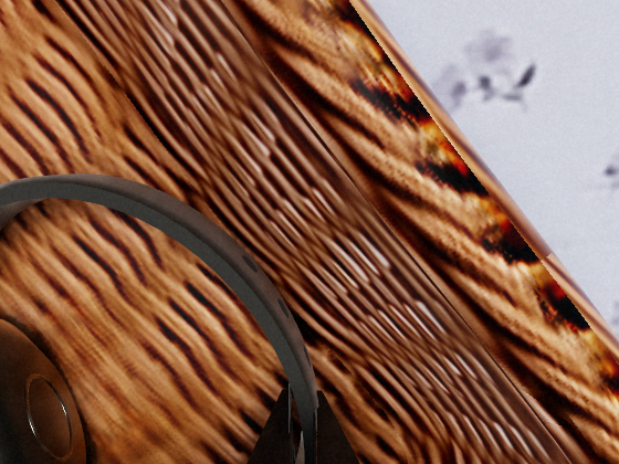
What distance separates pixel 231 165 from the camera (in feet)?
0.423

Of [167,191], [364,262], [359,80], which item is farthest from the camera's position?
[167,191]

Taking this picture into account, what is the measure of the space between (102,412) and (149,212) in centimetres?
5.2

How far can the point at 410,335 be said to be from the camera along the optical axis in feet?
0.410

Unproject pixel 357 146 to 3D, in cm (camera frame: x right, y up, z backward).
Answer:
(0.6, 1.0, -9.5)

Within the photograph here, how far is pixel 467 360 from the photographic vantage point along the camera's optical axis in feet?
0.376

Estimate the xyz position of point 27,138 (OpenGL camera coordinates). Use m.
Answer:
(-0.054, 0.018, -0.146)

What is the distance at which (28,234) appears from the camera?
14.8cm

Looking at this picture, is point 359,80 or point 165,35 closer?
point 359,80

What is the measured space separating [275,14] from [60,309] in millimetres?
83

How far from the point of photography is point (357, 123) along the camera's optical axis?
94 mm

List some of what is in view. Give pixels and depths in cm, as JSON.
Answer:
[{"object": "black wristwatch", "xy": [21, 429], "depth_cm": 12.3}]

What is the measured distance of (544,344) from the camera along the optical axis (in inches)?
3.82

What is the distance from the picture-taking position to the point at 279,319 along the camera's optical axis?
125mm

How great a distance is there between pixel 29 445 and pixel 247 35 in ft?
0.250

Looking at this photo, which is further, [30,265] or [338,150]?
[30,265]

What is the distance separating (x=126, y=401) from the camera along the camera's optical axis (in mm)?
152
